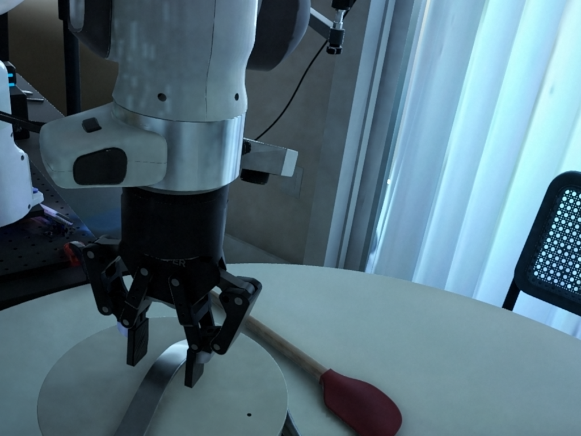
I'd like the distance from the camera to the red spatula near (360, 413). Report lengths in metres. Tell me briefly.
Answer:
Looks like 0.67 m.
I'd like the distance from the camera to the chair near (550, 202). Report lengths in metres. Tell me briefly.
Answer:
Looks like 1.24 m.
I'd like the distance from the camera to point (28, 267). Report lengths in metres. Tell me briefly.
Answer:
Looks like 0.86 m.
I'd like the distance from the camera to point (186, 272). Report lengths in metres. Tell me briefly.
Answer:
Looks like 0.45 m.
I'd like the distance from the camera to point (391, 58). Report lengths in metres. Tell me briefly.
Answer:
Looks like 1.87 m.
